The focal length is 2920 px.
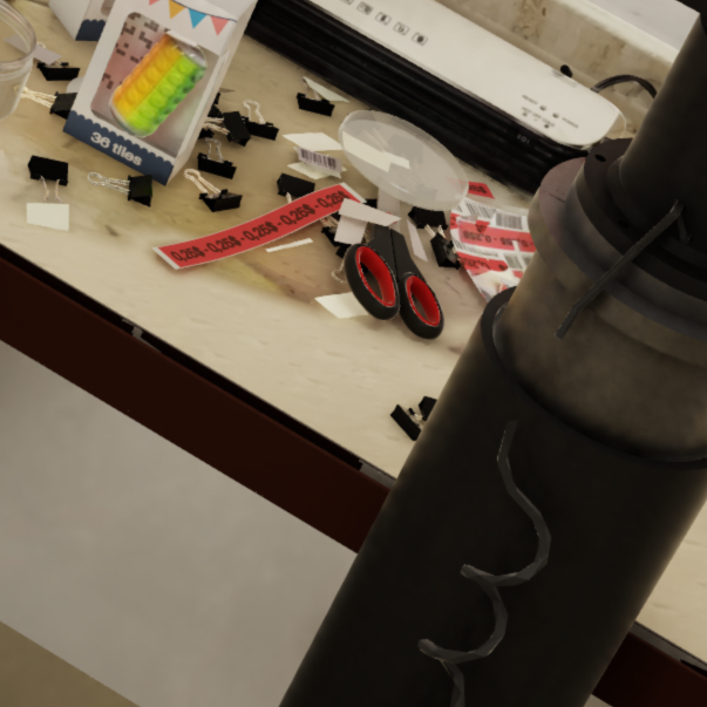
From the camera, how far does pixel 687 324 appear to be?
1.482 metres

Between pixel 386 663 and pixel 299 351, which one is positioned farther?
pixel 299 351

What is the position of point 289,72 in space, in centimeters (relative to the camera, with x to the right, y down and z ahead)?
(-4.8, -20.8, 215.8)

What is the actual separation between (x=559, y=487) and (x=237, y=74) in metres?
0.678

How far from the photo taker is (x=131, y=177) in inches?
76.73

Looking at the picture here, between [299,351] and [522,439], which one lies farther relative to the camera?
[299,351]

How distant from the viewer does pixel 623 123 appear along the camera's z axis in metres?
2.150

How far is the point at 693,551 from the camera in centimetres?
186.3

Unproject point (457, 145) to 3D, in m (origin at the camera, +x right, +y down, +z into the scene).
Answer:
(0.077, -0.153, 2.147)

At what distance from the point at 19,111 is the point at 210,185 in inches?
5.43

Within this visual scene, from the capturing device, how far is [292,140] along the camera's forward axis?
6.813ft

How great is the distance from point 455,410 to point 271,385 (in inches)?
10.75

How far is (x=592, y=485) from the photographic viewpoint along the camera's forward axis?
1.532 meters

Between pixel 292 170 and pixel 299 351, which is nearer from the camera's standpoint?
pixel 299 351

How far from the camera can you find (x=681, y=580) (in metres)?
1.832

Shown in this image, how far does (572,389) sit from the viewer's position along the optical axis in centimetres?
152.1

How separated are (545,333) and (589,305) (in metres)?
0.048
